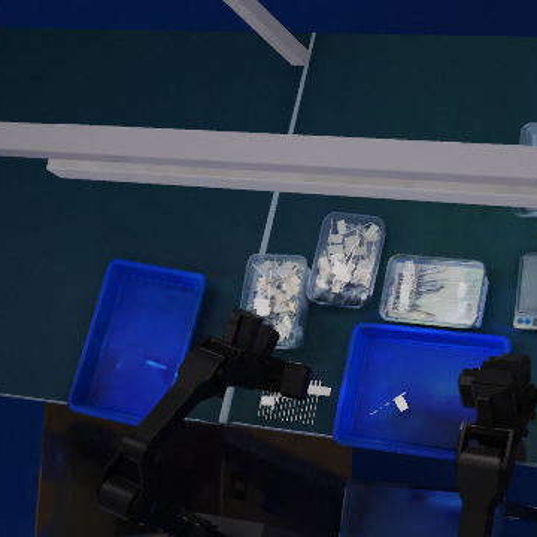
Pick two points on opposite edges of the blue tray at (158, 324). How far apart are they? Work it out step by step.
Actual size ≈ 30.4 cm
Opposite edges: (114, 420), (160, 267)
Size in the image = √((160 - 114)² + (420 - 267)²) = 160 px
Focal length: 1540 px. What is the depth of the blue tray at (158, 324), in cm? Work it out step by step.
Distance = focal length · actual size / size in the image = 1540 · 30.4 / 160 = 292.6 cm
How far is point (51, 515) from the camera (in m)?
3.215
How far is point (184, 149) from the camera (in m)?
1.905
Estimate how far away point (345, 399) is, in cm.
273.3
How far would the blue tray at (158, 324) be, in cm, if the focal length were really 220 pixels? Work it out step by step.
Distance = focal length · actual size / size in the image = 220 · 30.4 / 160 = 41.8 cm
